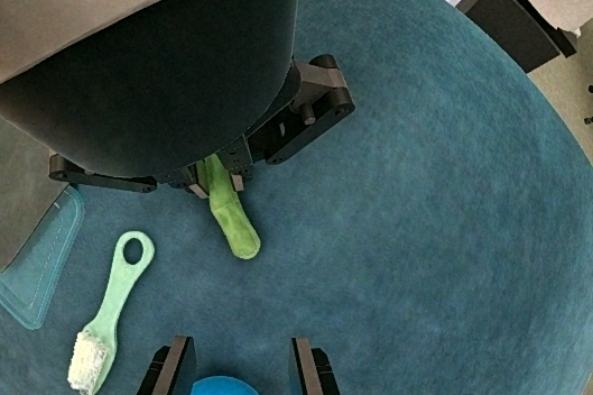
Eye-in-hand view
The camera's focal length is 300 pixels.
Operator: Which horizontal and vertical shift centers the end effector on the light green brush at (87, 378)? (Unit: centimetres)
Robot: left by 12.6, then down by 8.8
Operator: How far left or right should I steer the arm to line up with point (438, 376)? (Unit: centimetres)
Robot: right by 16.8
Operator: Should the jaws be shifted right to match up with point (196, 286)? Answer yes or no.
Robot: No
Operator: To aim straight at point (438, 376), how far up or down in the gripper's frame should the gripper travel? (Unit: centimetres)
Robot: down by 10.7
Operator: Approach-axis distance from fingertips to the light green brush at (87, 378), please. (Unit: centimetres)
Robot: 4.9
